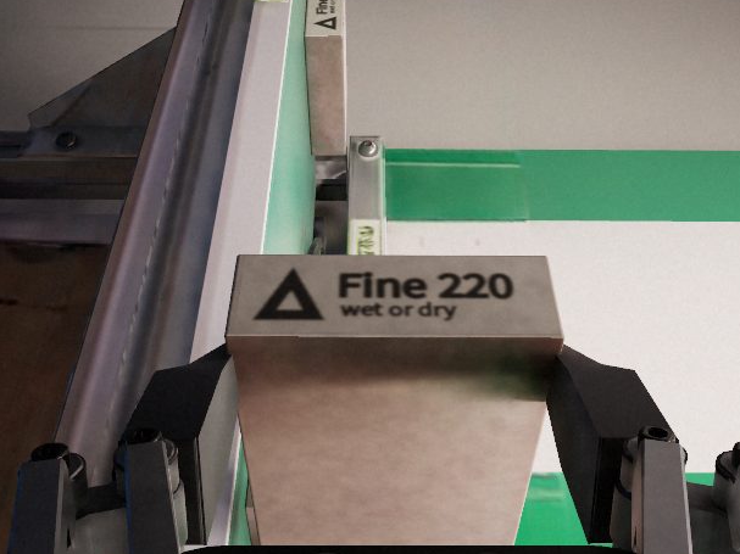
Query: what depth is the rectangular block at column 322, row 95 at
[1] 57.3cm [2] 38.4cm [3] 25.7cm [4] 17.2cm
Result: 1
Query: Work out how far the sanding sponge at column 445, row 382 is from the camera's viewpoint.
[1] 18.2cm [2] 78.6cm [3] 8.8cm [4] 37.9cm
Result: 1
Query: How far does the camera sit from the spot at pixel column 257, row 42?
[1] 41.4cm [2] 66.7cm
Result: 1
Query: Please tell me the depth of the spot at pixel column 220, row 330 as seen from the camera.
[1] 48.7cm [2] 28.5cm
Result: 2
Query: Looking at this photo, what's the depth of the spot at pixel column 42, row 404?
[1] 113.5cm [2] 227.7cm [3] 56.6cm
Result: 3
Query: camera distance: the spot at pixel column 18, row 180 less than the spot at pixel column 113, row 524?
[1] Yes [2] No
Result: 2
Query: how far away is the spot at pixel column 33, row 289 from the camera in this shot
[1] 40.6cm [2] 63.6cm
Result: 2
